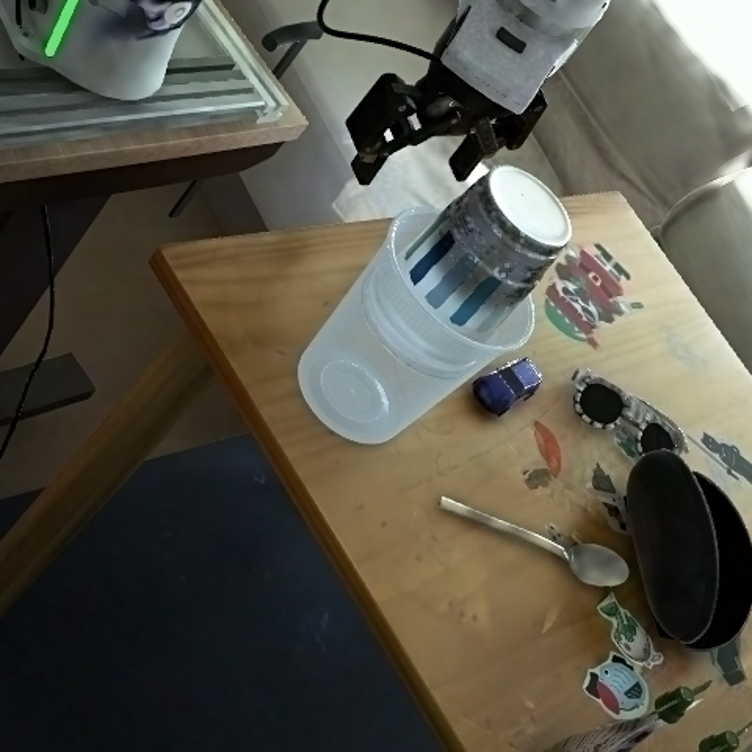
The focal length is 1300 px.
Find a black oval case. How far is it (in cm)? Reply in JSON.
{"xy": [683, 544], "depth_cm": 95.3}
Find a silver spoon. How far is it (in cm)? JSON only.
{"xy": [600, 560], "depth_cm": 97.4}
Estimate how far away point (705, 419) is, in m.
1.209
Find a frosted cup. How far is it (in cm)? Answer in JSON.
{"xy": [362, 386], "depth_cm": 84.7}
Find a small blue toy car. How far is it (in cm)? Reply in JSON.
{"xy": [494, 392], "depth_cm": 99.7}
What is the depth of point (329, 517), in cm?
83.6
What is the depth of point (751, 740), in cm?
97.8
